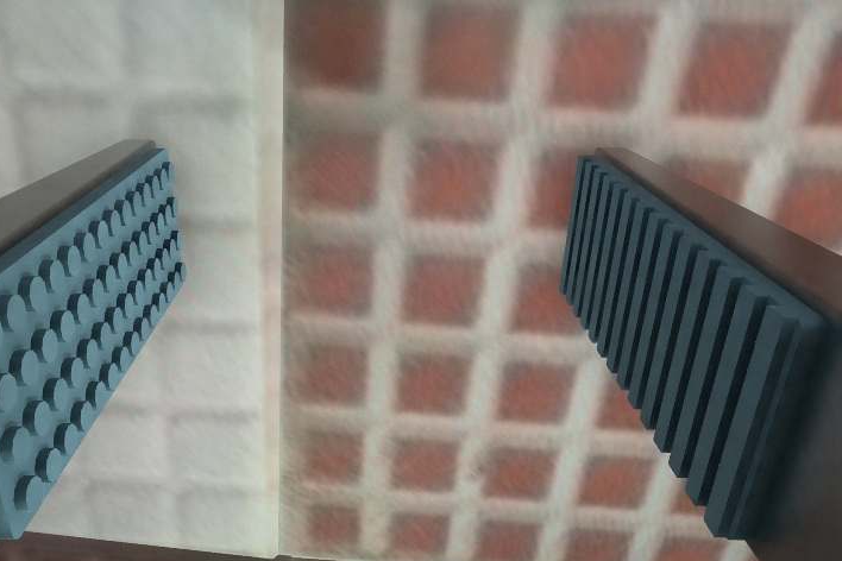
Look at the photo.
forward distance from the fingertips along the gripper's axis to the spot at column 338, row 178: 0.6 in.
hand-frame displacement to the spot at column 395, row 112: Right by 0.1 in, up by 0.5 in and forward by 0.6 in.
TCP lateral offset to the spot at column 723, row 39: Right by 2.2 in.
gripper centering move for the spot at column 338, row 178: Left by 0.3 in and up by 0.1 in.
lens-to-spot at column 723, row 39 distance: 4.3 in.
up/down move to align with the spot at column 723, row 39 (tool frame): Up by 1.0 in.
